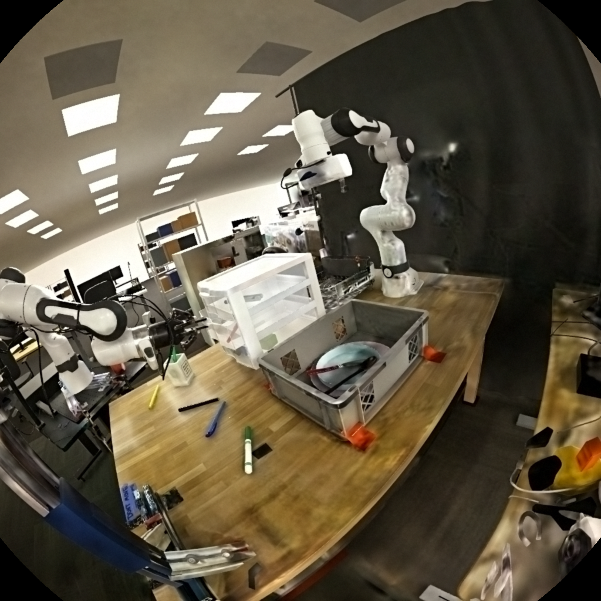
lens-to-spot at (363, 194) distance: 1409 mm
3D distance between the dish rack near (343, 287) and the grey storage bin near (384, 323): 313 mm
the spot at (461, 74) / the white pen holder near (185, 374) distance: 1655 mm
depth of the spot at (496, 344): 1113 mm
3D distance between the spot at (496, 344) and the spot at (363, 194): 1123 mm
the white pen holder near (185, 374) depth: 836 mm
